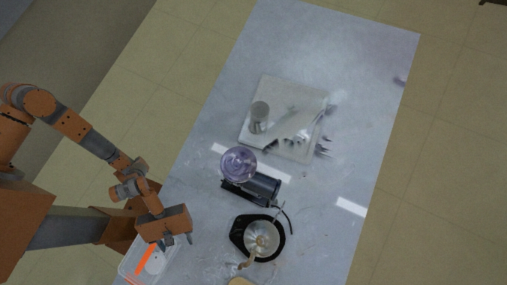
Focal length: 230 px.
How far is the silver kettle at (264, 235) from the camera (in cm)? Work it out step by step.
True size ≈ 13.9 cm
Endpoints: (244, 232), (279, 238)
Apparent size = √((279 - 244)² + (238 - 232)²) = 36 px
Depth = focal length · true size / apparent size = 230 · 13.9 / 36 = 88.8 cm
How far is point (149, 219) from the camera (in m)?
0.692
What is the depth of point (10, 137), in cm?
56.6
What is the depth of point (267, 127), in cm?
111.0
